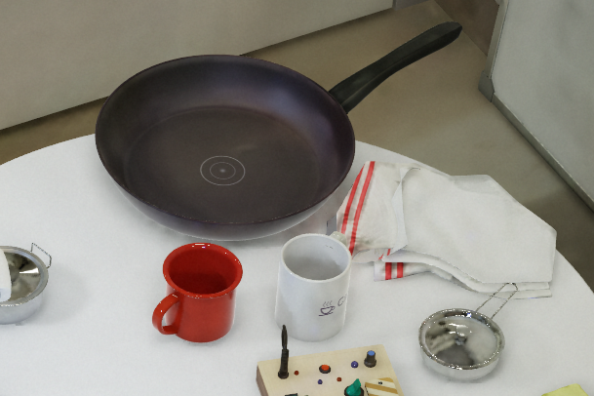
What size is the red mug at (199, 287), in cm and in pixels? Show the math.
Physical size ≈ 11.5 cm
Edge pixels: (188, 341), (209, 243)
Size in pixels = √((209 − 188)² + (341 − 243)²) = 100 px
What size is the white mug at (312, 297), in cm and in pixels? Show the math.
Physical size ≈ 12.4 cm
Edge pixels: (308, 342), (318, 234)
Size in pixels = √((318 − 308)² + (342 − 234)²) = 108 px
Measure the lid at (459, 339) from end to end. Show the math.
Physical size ≈ 9.8 cm
Edge pixels: (418, 339), (504, 339)
Size in pixels = 504 − 418 = 86 px
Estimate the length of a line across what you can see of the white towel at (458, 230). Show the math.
Physical size ≈ 26.5 cm
Edge pixels: (335, 214), (555, 243)
Size in pixels = √((555 − 335)² + (243 − 214)²) = 222 px
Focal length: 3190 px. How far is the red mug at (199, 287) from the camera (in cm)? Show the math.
Distance = focal length × physical size ÷ size in pixels = 3190 × 11.5 ÷ 100 = 366.9 cm
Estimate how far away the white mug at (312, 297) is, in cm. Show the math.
Distance = focal length × physical size ÷ size in pixels = 3190 × 12.4 ÷ 108 = 366.3 cm
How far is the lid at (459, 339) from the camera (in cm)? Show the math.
Distance = focal length × physical size ÷ size in pixels = 3190 × 9.8 ÷ 86 = 363.5 cm
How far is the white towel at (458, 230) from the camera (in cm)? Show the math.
Distance = focal length × physical size ÷ size in pixels = 3190 × 26.5 ÷ 222 = 380.8 cm
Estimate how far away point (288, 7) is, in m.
5.160
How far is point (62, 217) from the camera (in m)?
3.798
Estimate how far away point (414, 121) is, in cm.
508.3
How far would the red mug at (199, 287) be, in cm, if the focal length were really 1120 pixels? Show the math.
Distance = focal length × physical size ÷ size in pixels = 1120 × 11.5 ÷ 100 = 128.8 cm
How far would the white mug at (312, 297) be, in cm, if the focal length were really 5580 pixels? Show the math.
Distance = focal length × physical size ÷ size in pixels = 5580 × 12.4 ÷ 108 = 640.7 cm
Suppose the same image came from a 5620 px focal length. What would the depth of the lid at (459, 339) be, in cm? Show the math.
Distance = focal length × physical size ÷ size in pixels = 5620 × 9.8 ÷ 86 = 640.4 cm
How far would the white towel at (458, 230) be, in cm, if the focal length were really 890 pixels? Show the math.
Distance = focal length × physical size ÷ size in pixels = 890 × 26.5 ÷ 222 = 106.2 cm
